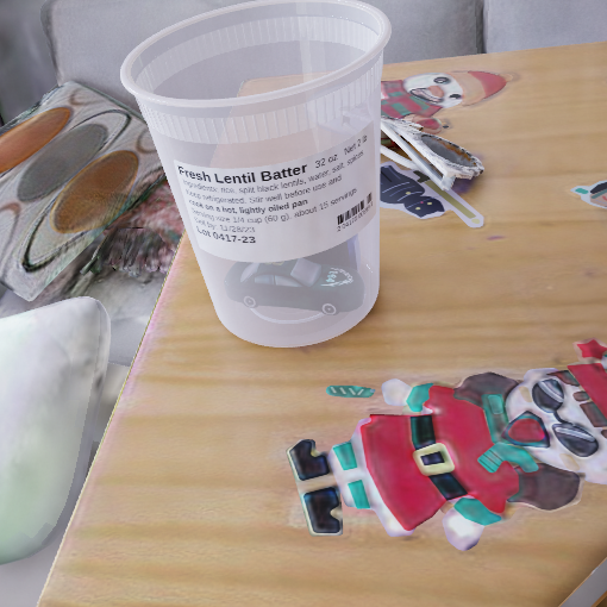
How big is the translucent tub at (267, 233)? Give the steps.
Real span ≈ 16.6 cm
Edges: (242, 339), (258, 0)
Span in the image = √((258 − 242)² + (339 − 0)²) = 339 px
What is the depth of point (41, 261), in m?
1.34
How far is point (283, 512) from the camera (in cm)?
31.0
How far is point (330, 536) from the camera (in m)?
0.30
